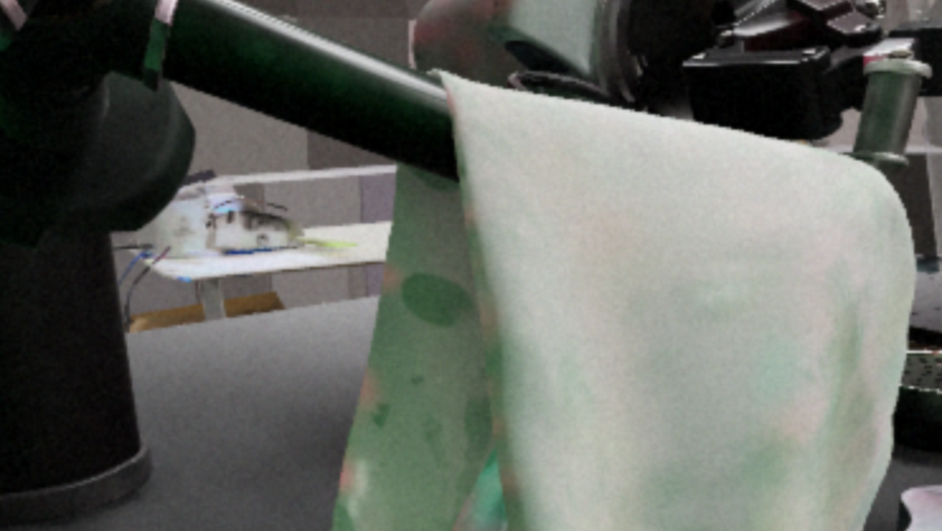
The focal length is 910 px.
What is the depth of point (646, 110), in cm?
41.1
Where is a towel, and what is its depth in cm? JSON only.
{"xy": [661, 435], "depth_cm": 20.8}
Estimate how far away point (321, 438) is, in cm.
54.2
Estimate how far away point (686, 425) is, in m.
0.208
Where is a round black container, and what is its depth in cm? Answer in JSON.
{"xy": [917, 423], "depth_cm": 48.1}
